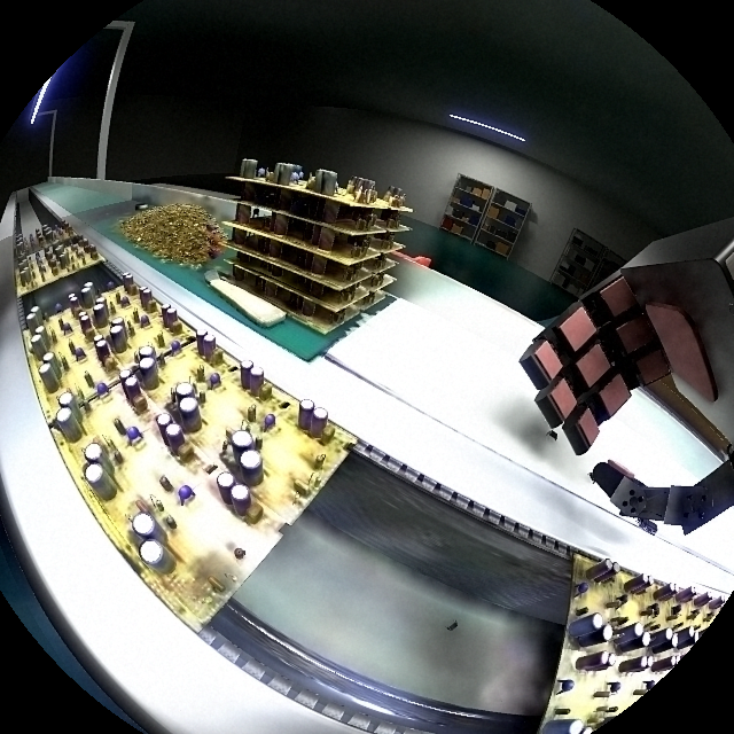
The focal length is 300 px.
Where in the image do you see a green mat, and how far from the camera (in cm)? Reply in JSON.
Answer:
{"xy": [289, 337], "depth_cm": 24.7}

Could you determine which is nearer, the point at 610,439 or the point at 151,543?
the point at 151,543

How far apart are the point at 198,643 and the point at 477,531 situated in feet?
0.592

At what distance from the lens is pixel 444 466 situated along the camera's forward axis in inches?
7.19

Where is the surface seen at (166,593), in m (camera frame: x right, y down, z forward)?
(-0.087, 0.099, 0.081)

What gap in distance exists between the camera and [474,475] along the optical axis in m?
0.182

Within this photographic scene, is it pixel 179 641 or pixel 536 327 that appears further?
pixel 536 327

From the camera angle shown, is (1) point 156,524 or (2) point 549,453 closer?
(1) point 156,524

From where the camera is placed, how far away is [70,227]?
12.26 inches

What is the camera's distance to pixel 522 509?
166 millimetres

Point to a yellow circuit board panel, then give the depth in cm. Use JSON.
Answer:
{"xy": [590, 606], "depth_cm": 10.8}

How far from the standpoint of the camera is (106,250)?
299mm

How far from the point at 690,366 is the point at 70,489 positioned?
343mm

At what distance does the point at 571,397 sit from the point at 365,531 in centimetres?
20.5

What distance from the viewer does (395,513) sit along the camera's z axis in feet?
0.667

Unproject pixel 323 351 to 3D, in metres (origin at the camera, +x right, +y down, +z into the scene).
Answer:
(-0.036, -0.013, 0.245)

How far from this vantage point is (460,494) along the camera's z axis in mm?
173

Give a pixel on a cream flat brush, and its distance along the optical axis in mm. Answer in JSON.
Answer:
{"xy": [264, 309], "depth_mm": 256}

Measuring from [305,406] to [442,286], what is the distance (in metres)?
0.252

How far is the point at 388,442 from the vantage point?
7.39 inches
